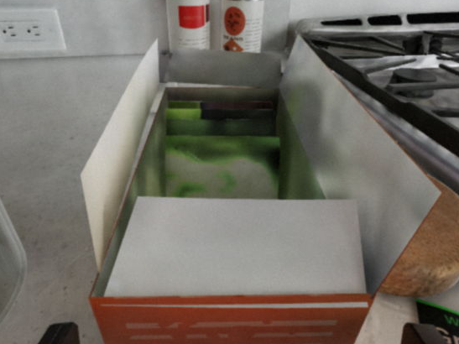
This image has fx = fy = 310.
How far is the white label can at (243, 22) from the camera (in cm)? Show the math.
True size ≈ 7.1 cm
Opposite edges: (221, 21), (262, 24)
Size in the image = √((262 − 221)² + (24 − 21)²) = 41 px
Distance from the camera = focal length × true size ÷ size in the image = 310 × 7.1 ÷ 41 = 53.7 cm
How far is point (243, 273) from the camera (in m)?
0.079
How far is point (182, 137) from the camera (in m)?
0.171
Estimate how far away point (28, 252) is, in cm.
21.5
